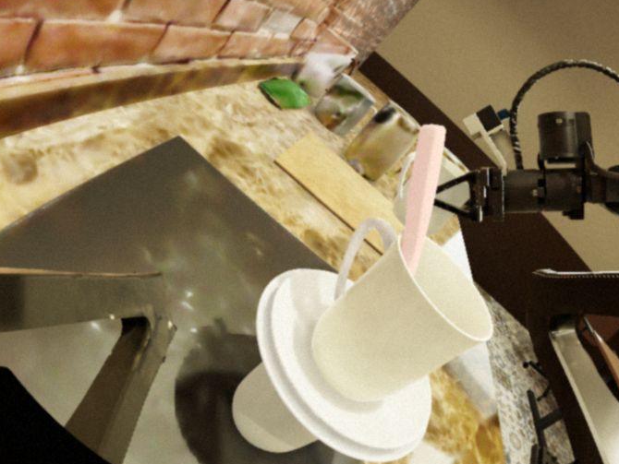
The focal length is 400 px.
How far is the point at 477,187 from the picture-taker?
0.435m

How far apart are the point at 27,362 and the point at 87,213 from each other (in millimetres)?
169

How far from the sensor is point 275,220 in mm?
575

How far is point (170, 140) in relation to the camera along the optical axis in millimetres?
531

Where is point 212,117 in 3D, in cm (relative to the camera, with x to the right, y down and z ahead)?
(-17.5, -20.2, 67.8)

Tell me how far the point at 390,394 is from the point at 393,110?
0.776m

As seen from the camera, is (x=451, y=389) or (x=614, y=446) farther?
(x=451, y=389)

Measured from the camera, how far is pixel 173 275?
14.95 inches

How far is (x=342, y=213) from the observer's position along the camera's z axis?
741 millimetres

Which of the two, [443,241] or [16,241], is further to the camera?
[443,241]

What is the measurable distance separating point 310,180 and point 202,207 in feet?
1.013

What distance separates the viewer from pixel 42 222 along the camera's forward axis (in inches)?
12.09

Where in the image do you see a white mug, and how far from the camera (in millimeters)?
[387,319], 214 millimeters

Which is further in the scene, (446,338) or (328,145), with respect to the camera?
(328,145)

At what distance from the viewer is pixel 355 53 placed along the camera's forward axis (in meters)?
1.137

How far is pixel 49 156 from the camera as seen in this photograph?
14.37 inches

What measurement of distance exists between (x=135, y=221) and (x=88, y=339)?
152mm

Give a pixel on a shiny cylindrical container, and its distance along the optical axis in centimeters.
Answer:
(355, 98), 101.2 centimeters

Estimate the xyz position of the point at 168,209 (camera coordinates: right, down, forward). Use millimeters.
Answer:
(-162, -23, 438)
